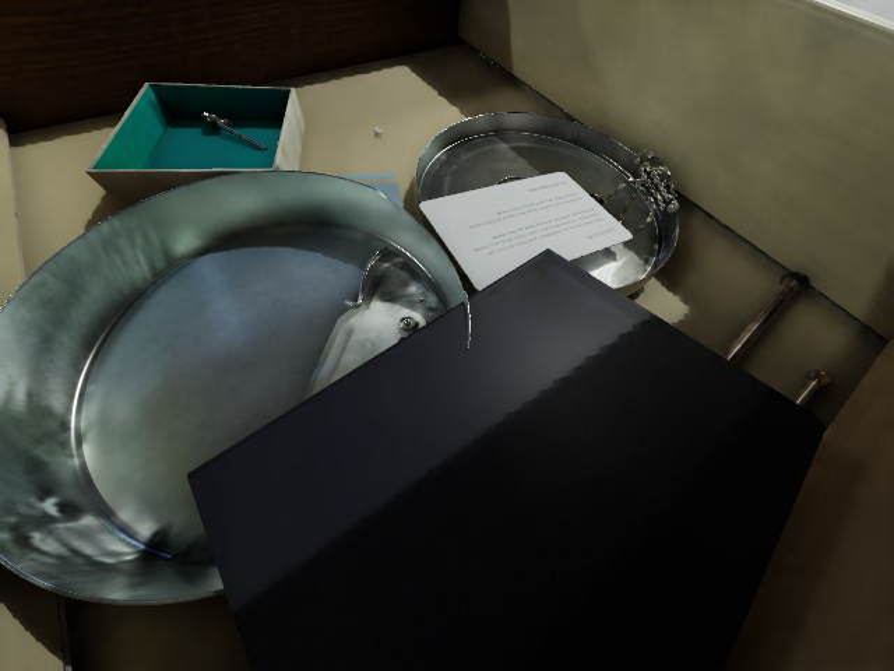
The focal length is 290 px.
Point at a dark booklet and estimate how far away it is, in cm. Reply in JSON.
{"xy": [648, 557], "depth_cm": 5.7}
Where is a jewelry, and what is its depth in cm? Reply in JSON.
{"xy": [669, 208], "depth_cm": 13.7}
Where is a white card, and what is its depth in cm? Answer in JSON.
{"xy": [471, 234], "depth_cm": 12.0}
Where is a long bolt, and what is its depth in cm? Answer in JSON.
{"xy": [816, 375], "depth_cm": 11.3}
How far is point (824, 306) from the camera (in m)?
0.14
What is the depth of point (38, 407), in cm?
8.2
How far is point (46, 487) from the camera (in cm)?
7.4
